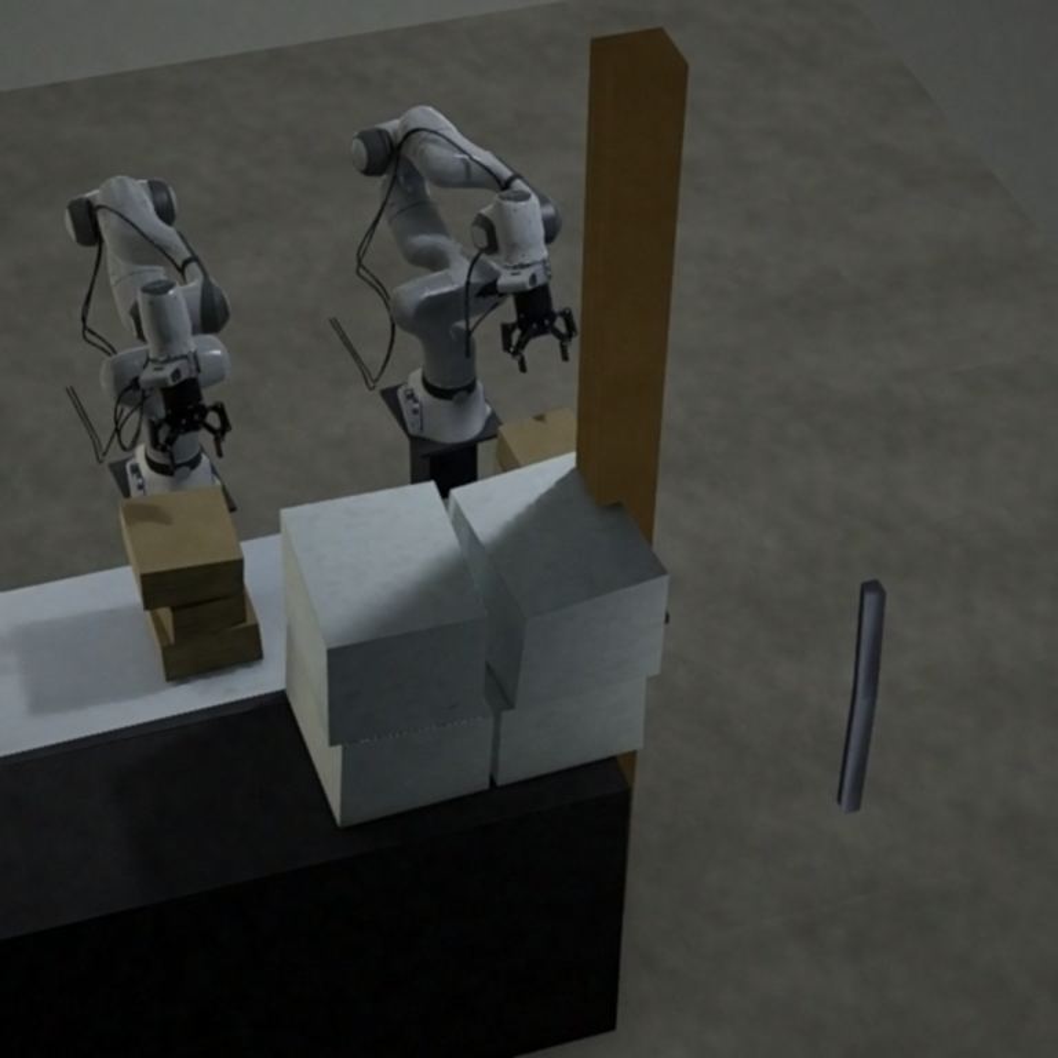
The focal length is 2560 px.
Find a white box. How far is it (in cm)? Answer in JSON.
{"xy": [529, 577], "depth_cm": 452.3}
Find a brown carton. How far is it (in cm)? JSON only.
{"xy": [196, 525], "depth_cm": 483.6}
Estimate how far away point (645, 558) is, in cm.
453.9
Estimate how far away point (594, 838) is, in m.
4.79
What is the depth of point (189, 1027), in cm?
477.5
